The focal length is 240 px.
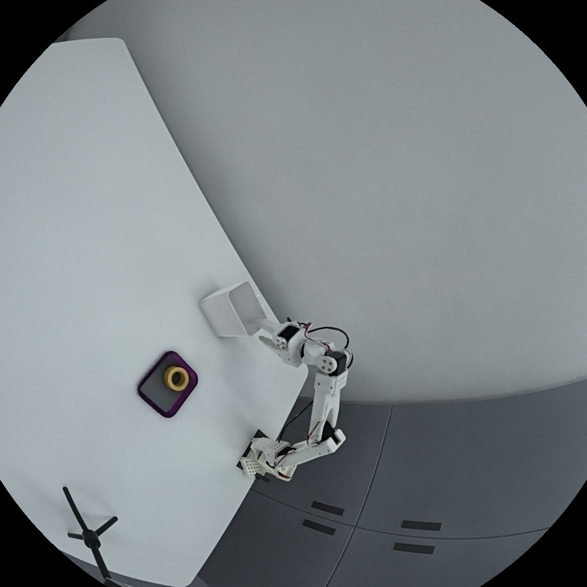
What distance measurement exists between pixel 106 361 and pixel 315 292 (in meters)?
0.495

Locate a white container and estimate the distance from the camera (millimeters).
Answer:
(237, 320), 407 millimeters

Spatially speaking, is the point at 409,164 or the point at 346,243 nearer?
the point at 409,164

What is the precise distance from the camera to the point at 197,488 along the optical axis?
0.344m

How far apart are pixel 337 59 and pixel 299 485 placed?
111.9 centimetres

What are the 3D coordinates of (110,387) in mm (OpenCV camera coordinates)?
(-289, 149, 282)

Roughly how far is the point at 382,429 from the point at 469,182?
0.758 m

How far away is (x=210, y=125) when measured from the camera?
0.445 metres

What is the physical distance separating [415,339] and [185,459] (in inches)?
23.84

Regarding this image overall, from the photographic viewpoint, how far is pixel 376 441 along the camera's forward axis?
658 mm

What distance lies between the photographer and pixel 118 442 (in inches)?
10.36

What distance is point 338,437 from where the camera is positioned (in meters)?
0.353

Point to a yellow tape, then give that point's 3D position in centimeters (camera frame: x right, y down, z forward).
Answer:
(169, 373), at (-21.1, 13.6, 35.5)

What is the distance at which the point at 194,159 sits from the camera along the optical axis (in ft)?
1.698

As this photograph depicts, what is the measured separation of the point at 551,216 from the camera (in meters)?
0.249

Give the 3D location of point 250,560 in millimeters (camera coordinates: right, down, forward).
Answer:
(-137, 842, 404)

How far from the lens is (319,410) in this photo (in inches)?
13.31

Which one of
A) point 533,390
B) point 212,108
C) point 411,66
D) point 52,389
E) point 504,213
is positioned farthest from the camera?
point 533,390

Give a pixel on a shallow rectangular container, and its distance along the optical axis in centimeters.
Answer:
(150,384), 33.7 centimeters

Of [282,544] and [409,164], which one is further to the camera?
[282,544]
